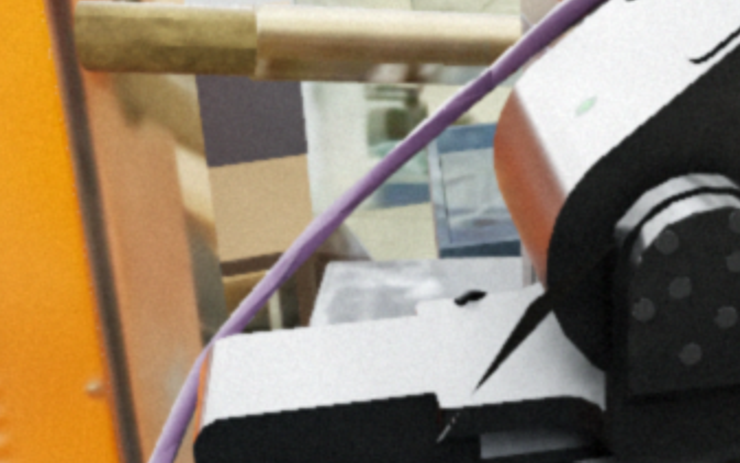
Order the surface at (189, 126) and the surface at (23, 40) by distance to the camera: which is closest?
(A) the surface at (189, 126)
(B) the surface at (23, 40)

B

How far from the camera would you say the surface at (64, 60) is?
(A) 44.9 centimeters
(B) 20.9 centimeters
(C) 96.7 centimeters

C

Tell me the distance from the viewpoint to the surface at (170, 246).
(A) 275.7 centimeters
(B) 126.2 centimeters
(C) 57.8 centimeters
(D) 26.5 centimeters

B

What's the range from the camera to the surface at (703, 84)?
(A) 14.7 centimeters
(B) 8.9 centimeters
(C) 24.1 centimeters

C

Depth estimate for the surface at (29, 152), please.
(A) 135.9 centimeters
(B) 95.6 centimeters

B

